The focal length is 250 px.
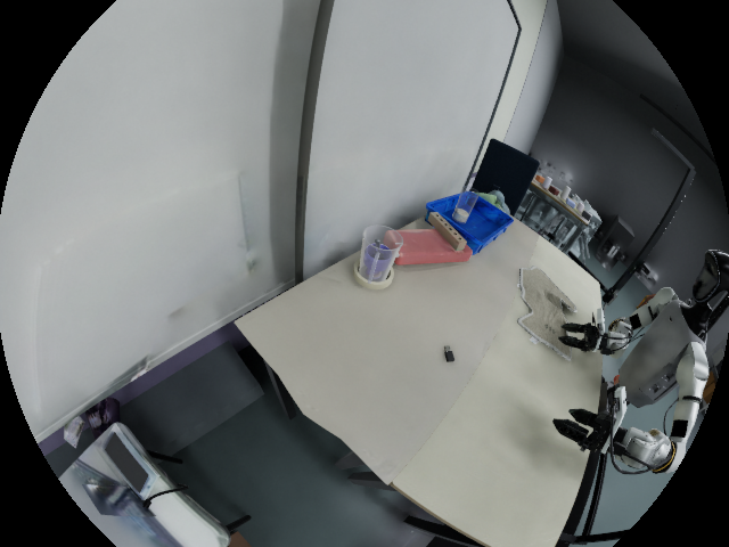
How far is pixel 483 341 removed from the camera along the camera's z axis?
1.723ft

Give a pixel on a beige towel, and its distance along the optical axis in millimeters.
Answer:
[549, 299], 665 millimeters

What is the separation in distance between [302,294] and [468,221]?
708mm

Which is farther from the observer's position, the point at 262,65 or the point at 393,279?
the point at 393,279

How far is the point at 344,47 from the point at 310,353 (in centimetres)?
56.5

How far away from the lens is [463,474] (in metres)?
0.312

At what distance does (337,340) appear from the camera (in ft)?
1.548

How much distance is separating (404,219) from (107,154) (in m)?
0.995

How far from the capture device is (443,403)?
1.338 feet

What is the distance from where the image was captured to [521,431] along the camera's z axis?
37.3cm

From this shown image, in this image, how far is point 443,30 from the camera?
1.490 ft

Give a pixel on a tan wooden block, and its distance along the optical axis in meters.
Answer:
[459, 244], 0.667 meters

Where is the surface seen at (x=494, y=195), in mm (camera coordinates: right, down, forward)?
(578, -346, 989)

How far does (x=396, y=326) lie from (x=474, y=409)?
9.24 inches

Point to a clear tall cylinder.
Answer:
(465, 196)

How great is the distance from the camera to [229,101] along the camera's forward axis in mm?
362

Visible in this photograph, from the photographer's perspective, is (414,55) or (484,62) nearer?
(414,55)

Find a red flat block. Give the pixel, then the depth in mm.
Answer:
(416, 244), 668 mm

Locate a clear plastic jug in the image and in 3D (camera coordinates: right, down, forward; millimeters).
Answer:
(373,256), at (18, -34, 530)

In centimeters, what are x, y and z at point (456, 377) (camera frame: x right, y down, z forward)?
(18.1, 20.5, 45.1)

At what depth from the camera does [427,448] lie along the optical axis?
34.5 centimetres

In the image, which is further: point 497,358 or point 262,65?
point 497,358
